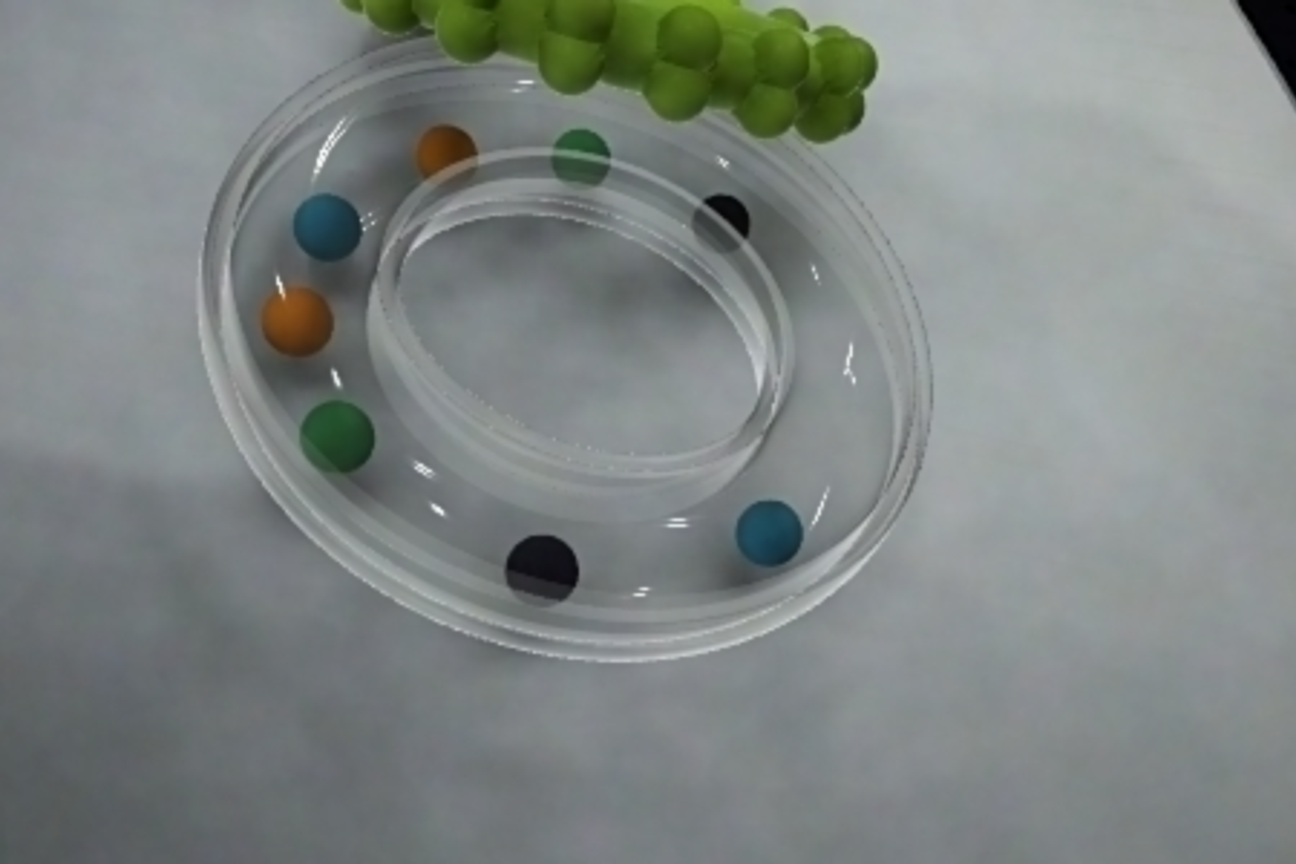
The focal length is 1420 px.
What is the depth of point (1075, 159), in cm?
23.3
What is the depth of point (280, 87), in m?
0.183
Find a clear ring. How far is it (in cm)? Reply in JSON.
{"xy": [718, 194], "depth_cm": 17.2}
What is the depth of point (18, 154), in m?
0.164
